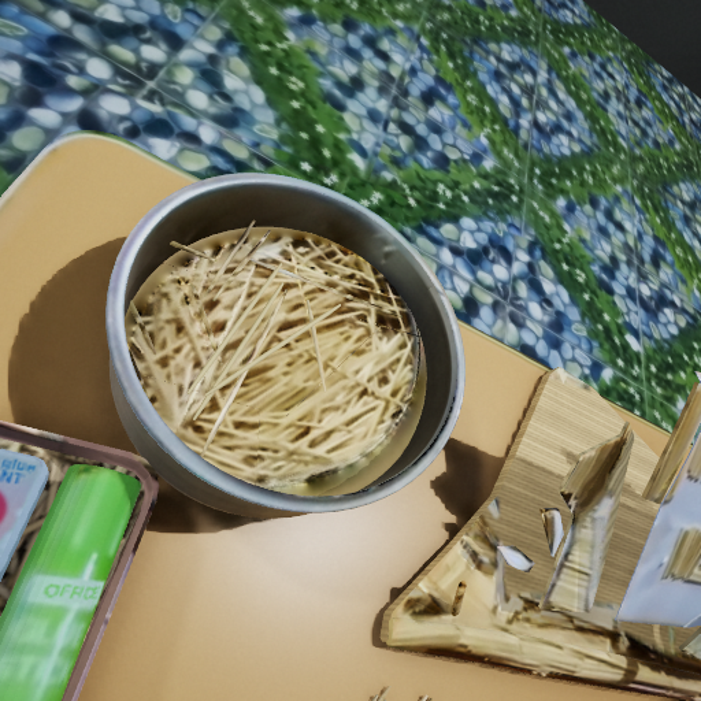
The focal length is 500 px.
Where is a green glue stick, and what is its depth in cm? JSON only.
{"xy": [74, 530], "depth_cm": 11.9}
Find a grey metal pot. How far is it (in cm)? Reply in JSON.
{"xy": [151, 247], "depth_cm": 15.6}
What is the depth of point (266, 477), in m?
0.16
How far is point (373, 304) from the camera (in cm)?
19.2
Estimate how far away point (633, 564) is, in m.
0.24
